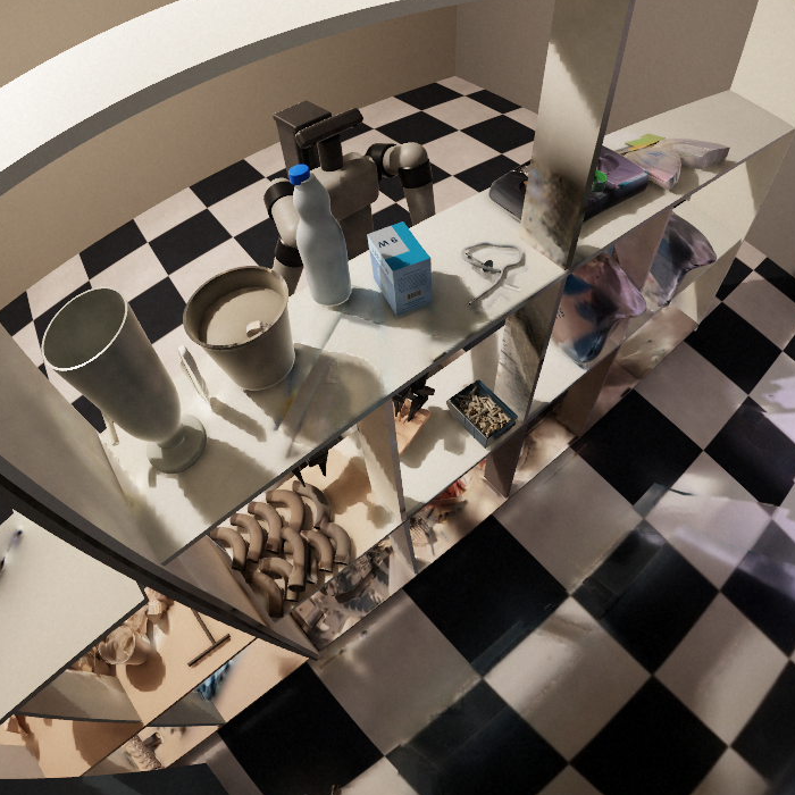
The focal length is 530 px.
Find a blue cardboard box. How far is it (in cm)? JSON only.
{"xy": [408, 281], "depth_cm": 84.0}
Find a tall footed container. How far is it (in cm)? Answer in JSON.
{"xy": [114, 340], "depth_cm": 50.1}
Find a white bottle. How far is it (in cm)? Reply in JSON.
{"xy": [314, 242], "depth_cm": 77.6}
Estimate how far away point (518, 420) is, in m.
1.448
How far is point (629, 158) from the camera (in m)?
1.157
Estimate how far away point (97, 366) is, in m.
0.497
